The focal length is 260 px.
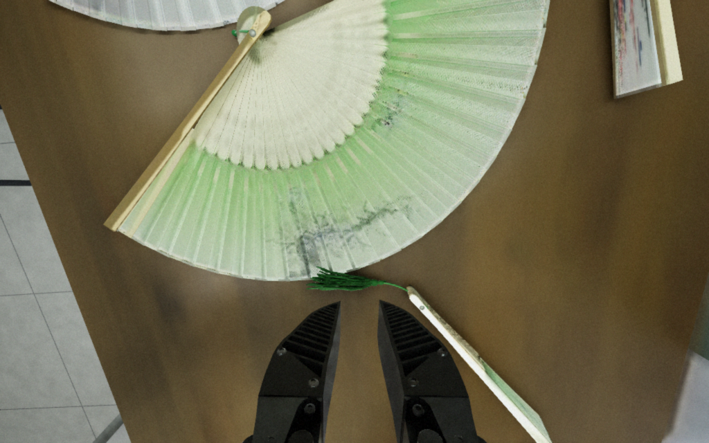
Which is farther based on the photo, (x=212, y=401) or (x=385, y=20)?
(x=212, y=401)

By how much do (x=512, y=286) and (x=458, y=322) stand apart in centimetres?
6.0

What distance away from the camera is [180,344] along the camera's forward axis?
0.273 metres

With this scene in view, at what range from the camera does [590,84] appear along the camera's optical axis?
0.203 metres

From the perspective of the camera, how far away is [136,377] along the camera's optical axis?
0.936ft

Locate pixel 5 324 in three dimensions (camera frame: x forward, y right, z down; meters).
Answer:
(1.158, -1.528, 0.450)

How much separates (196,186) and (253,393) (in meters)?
0.228

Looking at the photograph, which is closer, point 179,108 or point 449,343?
point 179,108

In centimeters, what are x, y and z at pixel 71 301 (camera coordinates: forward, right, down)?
(112.0, -119.7, 33.8)

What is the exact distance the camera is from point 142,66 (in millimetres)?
208

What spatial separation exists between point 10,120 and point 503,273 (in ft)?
1.459

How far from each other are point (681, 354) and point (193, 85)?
512 mm

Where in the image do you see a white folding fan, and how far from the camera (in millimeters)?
[641, 49], 174 millimeters

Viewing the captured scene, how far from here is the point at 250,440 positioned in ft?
0.256

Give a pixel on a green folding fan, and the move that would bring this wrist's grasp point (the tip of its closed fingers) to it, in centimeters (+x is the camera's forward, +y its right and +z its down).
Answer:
[354,169], offset (5.9, -0.3, -9.9)

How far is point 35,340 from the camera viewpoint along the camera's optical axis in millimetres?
1175

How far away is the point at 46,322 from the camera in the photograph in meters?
1.149

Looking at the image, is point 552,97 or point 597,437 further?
point 597,437

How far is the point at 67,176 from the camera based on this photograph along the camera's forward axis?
0.232 metres
